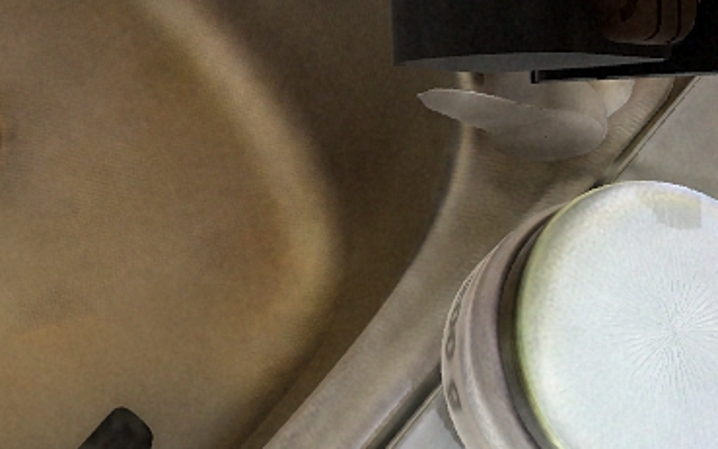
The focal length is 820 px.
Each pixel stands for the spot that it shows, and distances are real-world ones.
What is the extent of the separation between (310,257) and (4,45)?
0.218 metres

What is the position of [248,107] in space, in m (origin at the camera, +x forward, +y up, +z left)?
(0.468, 0.067, 0.063)

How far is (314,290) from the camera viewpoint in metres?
0.432

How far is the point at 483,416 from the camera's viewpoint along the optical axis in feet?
0.634

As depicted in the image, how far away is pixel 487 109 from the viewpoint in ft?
0.676

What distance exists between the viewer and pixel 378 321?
0.250 m

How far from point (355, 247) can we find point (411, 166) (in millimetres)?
98

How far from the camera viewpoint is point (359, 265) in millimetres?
390

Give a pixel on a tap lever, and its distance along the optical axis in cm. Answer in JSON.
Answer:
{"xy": [528, 111], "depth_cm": 21.3}

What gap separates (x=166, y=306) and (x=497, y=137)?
0.252 meters

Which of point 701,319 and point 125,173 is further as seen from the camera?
point 125,173

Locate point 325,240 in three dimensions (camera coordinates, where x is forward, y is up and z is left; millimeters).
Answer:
(439, -8, 17)

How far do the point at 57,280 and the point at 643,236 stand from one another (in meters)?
0.334

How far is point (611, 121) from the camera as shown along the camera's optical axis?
283 mm

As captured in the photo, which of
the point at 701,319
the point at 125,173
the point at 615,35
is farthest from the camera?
the point at 125,173

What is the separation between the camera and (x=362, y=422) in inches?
9.07

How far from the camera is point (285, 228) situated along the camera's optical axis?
44.9cm

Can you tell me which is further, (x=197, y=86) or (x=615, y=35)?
(x=197, y=86)
